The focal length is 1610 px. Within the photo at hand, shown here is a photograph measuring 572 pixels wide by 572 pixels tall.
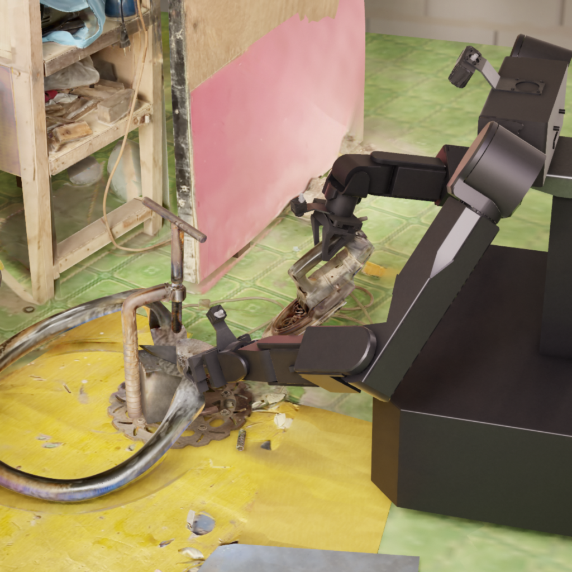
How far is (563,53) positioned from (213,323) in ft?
2.57

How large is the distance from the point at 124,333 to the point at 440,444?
66.0 cm

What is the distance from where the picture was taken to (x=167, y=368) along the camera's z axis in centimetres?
305.0

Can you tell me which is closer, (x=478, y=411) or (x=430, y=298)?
(x=430, y=298)

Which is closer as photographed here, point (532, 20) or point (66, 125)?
point (66, 125)

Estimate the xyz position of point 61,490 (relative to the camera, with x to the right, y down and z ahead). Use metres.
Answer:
(-0.399, 0.363, 2.867)

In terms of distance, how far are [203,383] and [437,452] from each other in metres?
0.45

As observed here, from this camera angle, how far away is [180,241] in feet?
9.76

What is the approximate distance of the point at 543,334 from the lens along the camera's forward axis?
2848mm

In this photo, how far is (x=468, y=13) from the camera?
4.72m

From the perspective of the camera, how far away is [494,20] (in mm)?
4709

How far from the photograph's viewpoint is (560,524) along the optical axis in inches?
108.49

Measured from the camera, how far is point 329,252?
3162mm

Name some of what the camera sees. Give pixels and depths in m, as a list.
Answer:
- rusty clothes iron [337, 276]: 3.189 m
- brown power cord [204, 303]: 3.486 m
- tan hanging cable [104, 196]: 3.554 m
- rusty metal contraption [149, 387]: 3.065 m
- light tan wood block [81, 129]: 3.414 m
- long wood block [118, 100]: 3.495 m

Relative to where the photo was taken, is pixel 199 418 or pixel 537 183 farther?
pixel 199 418

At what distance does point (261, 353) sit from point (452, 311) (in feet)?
1.39

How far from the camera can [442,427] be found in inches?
107.20

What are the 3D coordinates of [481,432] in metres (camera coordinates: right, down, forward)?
(0.327, 0.245, 2.705)
